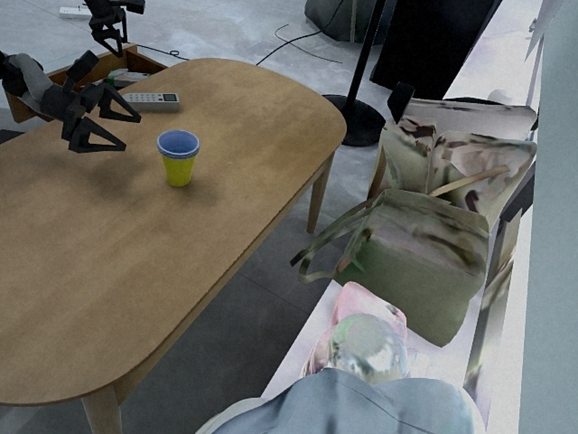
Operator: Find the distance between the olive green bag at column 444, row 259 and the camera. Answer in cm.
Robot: Around 61 cm
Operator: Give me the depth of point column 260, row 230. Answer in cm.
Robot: Around 75 cm
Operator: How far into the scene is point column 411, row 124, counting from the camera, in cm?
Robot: Around 78 cm
